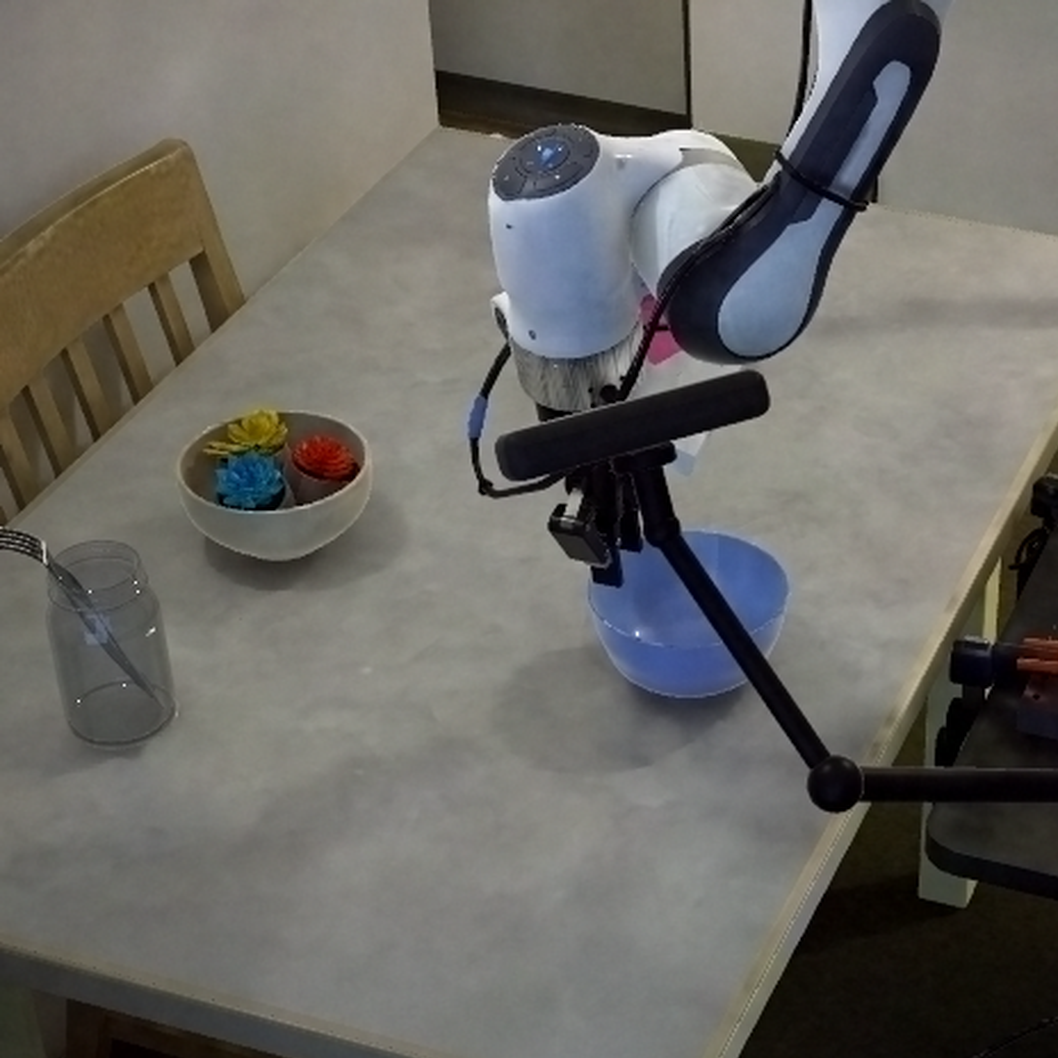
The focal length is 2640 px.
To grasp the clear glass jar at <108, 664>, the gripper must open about 0.3 feet.
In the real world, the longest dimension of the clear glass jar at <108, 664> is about 0.5 feet.
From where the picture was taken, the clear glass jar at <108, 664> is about 6.1 feet away.
